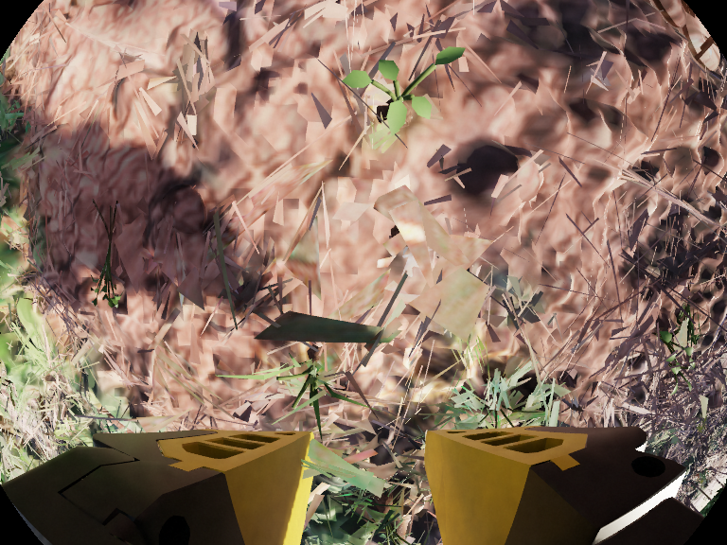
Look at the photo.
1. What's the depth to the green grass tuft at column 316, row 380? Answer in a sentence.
In this image, the depth of the green grass tuft at column 316, row 380 is roughly 106mm.
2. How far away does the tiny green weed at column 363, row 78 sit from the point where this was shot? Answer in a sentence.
Relative to the camera, the tiny green weed at column 363, row 78 sits at a depth of 75mm.
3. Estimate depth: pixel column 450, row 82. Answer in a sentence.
The camera sees pixel column 450, row 82 at a depth of 98mm.
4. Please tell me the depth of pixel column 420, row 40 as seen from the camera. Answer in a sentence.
From where the picture was taken, pixel column 420, row 40 is about 89mm away.
